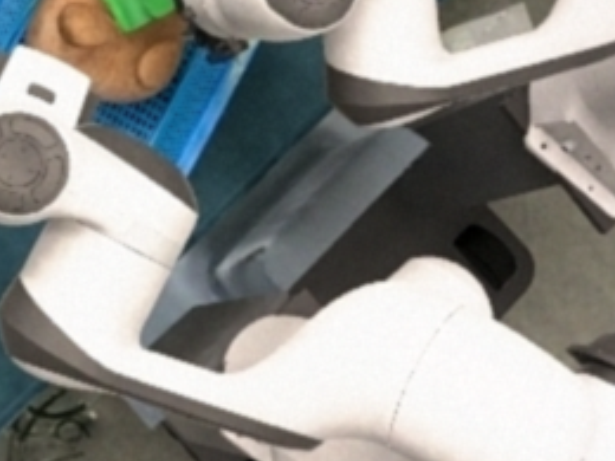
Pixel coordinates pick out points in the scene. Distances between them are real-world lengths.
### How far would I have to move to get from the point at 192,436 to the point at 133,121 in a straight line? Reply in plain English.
Straight line: 58 centimetres.

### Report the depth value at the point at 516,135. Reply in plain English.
176 centimetres, roughly.

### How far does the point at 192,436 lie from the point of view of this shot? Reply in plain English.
198 centimetres from the camera.

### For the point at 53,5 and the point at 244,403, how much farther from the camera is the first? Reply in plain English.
About 54 centimetres.

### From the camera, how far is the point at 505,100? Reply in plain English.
Roughly 170 centimetres from the viewpoint.

